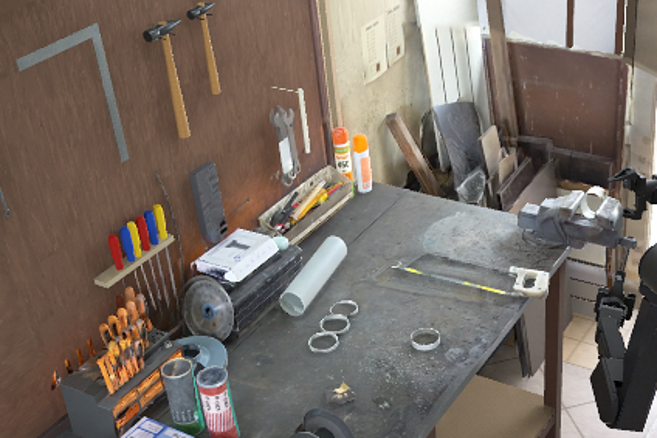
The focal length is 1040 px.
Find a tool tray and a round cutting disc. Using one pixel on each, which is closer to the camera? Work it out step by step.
Tool tray: pixel (267, 220), depth: about 297.9 cm
Round cutting disc: pixel (220, 308), depth: about 265.6 cm
Depths: 265.6 < 297.9
Closer to the camera: round cutting disc
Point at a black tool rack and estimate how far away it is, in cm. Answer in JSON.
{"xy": [95, 410], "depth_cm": 233.2}
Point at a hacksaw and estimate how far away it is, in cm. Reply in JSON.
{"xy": [541, 276], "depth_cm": 282.6}
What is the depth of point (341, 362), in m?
2.600
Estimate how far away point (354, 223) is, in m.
3.171
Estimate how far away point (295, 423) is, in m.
2.420
